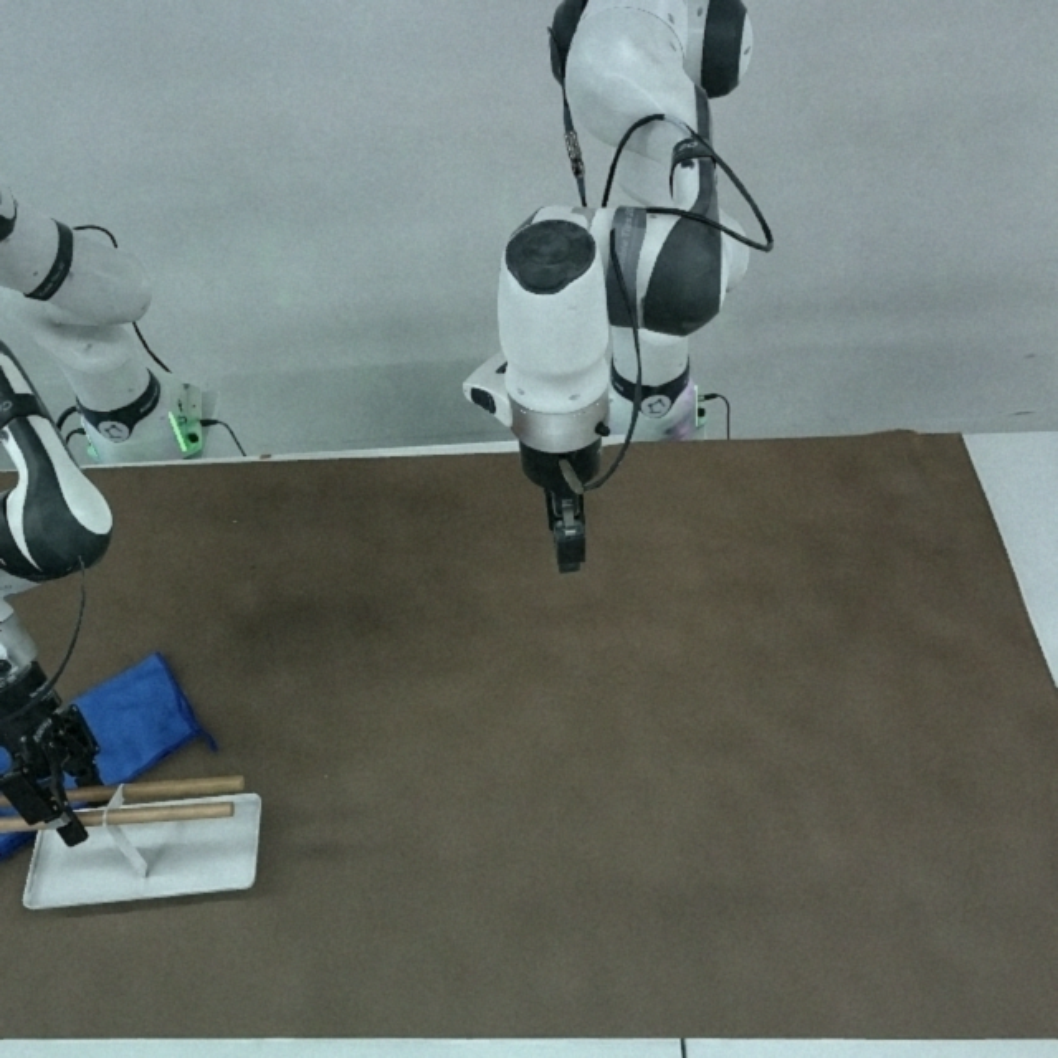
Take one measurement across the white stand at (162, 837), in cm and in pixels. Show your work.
True size ≈ 24.4 cm
Edge pixels: (33, 850), (259, 828)
Size in pixels = √((259 - 33)² + (850 - 828)²) = 227 px
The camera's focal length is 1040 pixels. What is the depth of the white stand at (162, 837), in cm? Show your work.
Depth = focal length · true size / size in pixels = 1040 · 24.4 / 227 = 111.8 cm
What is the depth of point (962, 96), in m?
1.733
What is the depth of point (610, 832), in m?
1.146
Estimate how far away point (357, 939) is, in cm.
109.0
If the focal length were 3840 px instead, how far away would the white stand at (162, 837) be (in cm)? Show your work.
Depth = focal length · true size / size in pixels = 3840 · 24.4 / 227 = 412.8 cm
